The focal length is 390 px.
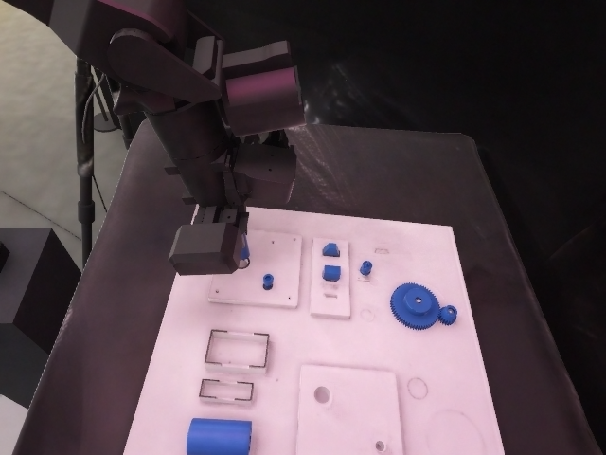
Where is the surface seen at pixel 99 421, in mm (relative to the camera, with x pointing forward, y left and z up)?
(401, 207, -197)

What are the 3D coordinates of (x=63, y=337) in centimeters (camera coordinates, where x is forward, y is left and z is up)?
(45.2, 27.4, -12.7)

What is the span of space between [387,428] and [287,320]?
160 mm

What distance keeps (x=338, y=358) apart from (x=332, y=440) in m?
0.09

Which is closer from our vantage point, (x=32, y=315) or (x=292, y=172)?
(x=292, y=172)

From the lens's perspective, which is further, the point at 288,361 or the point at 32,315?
the point at 32,315

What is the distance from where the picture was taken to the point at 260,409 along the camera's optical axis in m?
0.42

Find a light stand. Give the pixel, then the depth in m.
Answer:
[82,68], 0.639 m

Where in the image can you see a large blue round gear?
(422,320)

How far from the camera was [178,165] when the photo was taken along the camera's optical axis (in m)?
0.35

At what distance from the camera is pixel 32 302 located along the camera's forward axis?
1.633 feet

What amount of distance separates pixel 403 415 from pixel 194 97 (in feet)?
1.24

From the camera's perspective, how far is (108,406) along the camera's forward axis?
410 millimetres

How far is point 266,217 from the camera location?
57.7 centimetres

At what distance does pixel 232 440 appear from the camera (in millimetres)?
367

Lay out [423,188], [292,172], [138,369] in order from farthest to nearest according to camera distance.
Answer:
[423,188]
[138,369]
[292,172]

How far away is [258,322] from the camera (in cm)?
47.5

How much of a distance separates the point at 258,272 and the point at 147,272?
145 mm

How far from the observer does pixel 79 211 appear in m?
0.80
